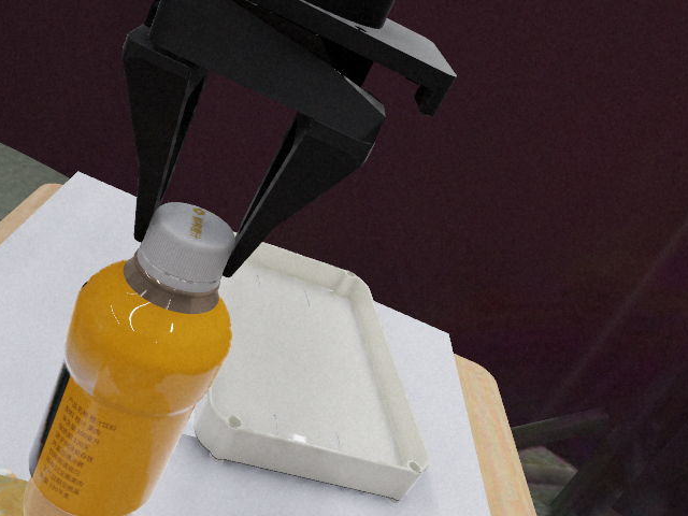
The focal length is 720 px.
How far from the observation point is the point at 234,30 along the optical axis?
0.651 ft

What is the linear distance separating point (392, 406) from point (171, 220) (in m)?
0.492

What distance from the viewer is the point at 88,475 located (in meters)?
0.269

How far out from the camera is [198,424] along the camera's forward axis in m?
0.562

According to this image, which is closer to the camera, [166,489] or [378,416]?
[166,489]

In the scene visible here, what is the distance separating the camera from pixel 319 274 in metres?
0.855

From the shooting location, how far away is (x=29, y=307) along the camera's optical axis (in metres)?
0.603

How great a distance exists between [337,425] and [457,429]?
0.536ft

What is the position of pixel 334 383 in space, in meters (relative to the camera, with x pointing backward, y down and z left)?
(-0.704, 0.122, 0.009)

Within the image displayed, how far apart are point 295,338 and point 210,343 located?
48.4cm

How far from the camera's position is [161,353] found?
0.245m

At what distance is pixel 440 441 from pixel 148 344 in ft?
1.719

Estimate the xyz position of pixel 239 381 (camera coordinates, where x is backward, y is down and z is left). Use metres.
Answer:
(-0.637, 0.109, 0.093)

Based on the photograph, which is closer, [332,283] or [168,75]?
[168,75]

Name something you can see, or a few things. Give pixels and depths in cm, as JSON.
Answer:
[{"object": "orange juice bottle", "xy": [132, 380], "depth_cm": 24.7}]

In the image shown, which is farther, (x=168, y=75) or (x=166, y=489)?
(x=166, y=489)

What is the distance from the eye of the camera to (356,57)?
0.812 feet

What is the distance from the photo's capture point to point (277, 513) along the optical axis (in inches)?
21.21
